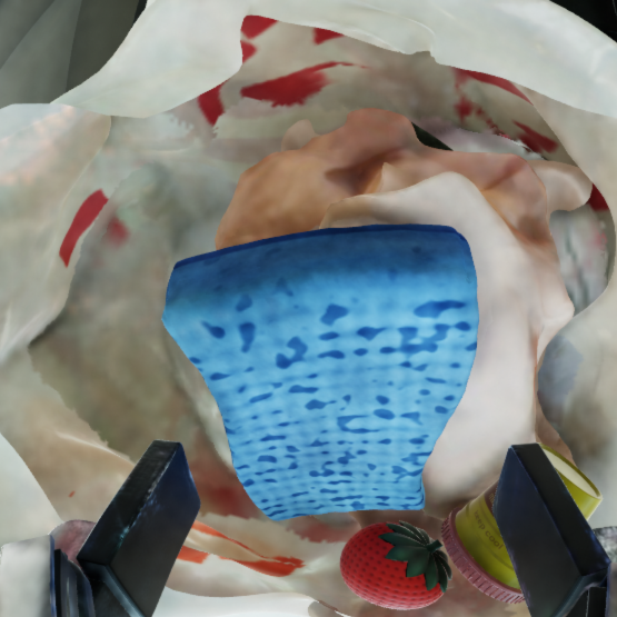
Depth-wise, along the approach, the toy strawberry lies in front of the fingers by 1.3 cm.
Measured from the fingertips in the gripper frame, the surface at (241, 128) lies 5.6 cm left, 9.8 cm up and 13.0 cm forward.
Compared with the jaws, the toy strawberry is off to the right.
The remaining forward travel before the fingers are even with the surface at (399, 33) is 1.4 cm.
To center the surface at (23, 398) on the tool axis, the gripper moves 16.8 cm left and 2.4 cm down.
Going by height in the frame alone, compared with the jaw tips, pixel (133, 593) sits lower.
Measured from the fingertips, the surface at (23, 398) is 17.7 cm away.
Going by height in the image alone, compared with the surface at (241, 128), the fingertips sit lower.
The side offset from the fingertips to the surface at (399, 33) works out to 1.2 cm right.
